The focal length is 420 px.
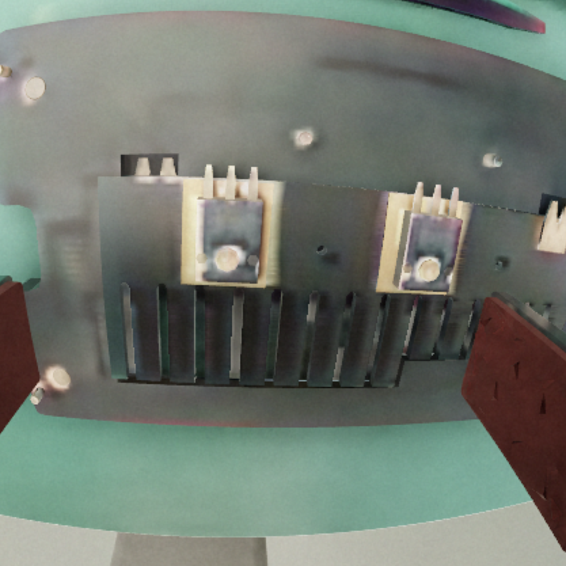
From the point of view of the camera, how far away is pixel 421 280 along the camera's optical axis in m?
0.113

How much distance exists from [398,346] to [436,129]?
0.211 feet

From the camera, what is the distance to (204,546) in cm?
31.7

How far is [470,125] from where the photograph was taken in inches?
4.13

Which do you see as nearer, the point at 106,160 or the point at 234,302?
the point at 106,160

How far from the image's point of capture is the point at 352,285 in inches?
4.62

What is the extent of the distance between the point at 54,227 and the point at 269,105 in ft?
0.213

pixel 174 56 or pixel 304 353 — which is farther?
pixel 304 353

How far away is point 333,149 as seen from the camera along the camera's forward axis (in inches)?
4.10

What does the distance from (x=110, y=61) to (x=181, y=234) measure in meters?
0.049

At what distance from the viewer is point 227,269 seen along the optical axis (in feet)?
0.338

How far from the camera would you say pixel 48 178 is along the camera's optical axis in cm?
9.8

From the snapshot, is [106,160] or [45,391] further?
[45,391]

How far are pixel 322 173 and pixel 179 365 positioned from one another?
0.068 meters

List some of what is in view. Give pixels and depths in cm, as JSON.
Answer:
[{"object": "finished black heat sink", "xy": [435, 259], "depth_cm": 11.1}]

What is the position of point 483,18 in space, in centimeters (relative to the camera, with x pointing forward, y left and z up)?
(10.2, -6.2, 8.0)

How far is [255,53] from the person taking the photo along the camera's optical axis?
9.4 centimetres

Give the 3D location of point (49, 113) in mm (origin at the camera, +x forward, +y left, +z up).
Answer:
(92, 59, 45)
